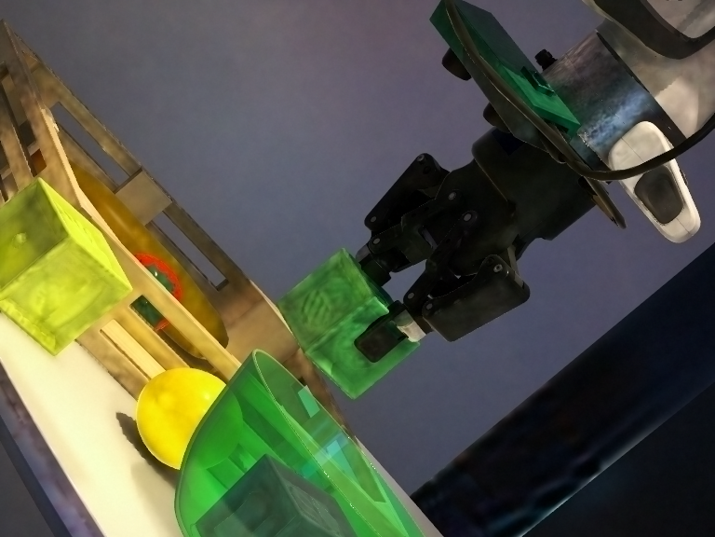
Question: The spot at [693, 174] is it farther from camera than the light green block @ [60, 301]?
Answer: yep

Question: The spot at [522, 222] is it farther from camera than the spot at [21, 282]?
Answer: yep

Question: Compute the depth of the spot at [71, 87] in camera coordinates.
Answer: Estimated at 2.45 metres.

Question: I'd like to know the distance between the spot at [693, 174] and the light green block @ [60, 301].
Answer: approx 1.39 metres

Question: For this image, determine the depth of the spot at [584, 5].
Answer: 2.56 metres.

